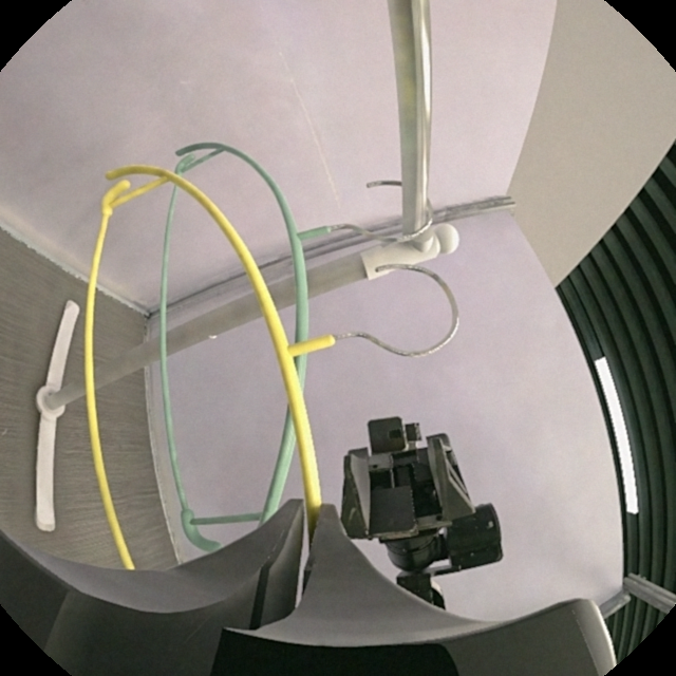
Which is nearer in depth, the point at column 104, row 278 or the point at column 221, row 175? The point at column 221, row 175, it seems.
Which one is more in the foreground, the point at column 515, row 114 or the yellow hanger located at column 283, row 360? The yellow hanger located at column 283, row 360, I think.
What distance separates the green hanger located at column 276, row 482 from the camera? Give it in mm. Estimated at 132 millimeters.
